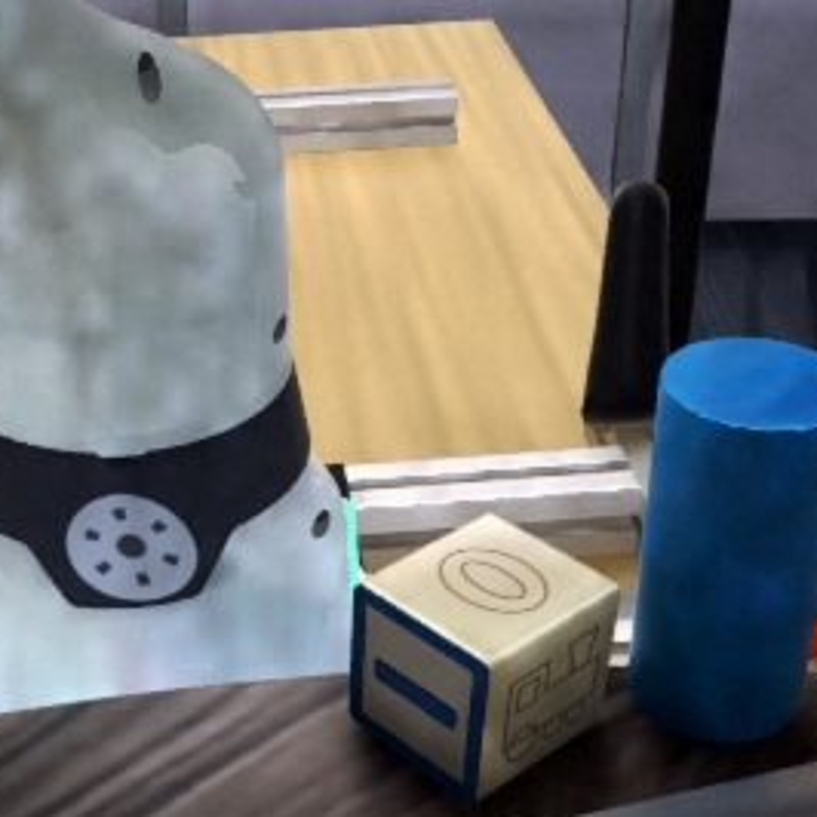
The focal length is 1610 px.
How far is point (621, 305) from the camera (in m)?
0.750
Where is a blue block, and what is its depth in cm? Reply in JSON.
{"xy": [790, 443], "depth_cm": 23.3}
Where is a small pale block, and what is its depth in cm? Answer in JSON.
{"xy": [505, 680], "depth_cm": 24.0}
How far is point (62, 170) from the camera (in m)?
0.424
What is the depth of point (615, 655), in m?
0.615
